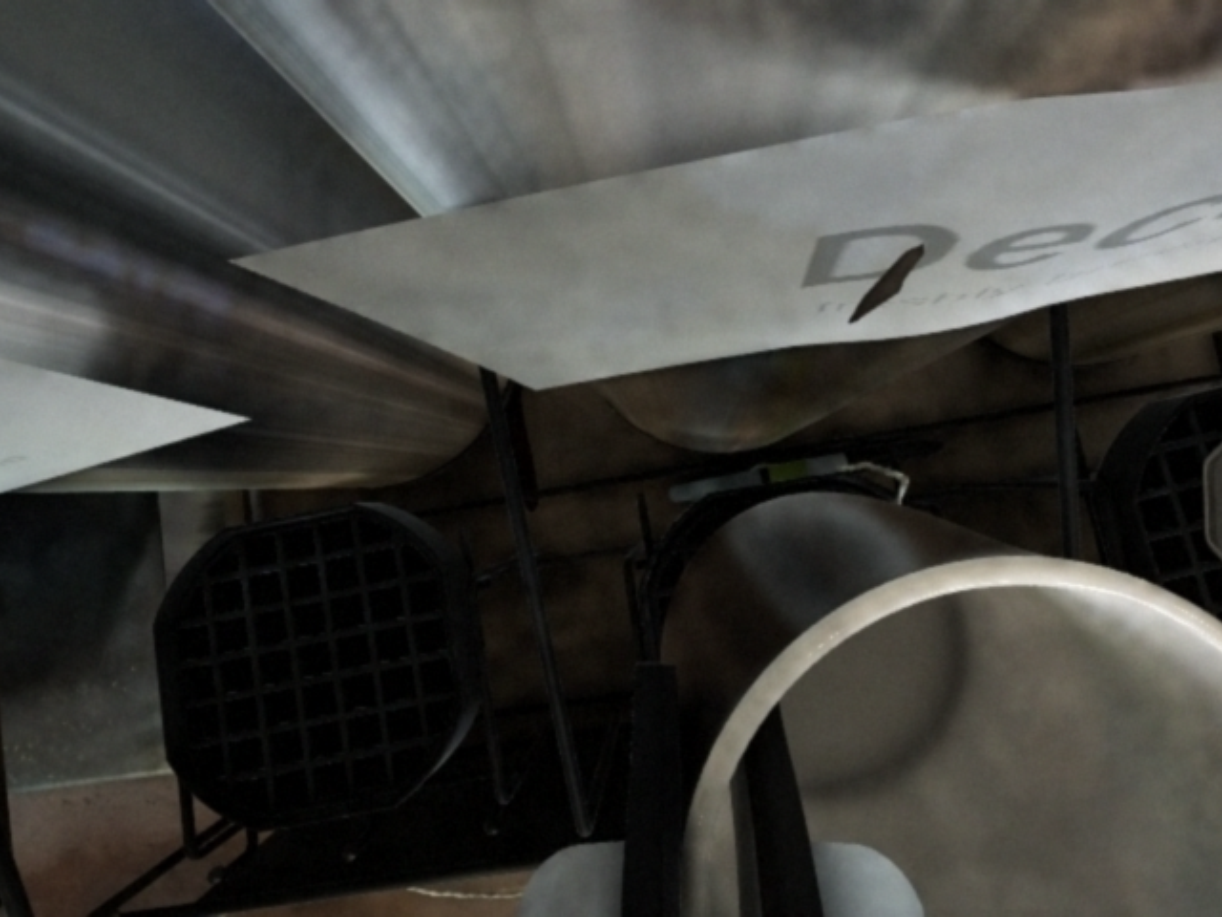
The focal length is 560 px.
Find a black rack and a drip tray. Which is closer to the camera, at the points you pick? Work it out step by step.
Black rack: at (476, 818), depth ~ 22.9 cm
Drip tray: at (170, 730), depth ~ 19.1 cm
Depths: 19.1 < 22.9
Closer: drip tray
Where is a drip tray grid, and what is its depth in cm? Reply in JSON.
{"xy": [394, 784], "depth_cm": 19.0}
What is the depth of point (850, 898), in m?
0.064
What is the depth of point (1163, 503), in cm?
20.0
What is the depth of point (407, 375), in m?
0.194
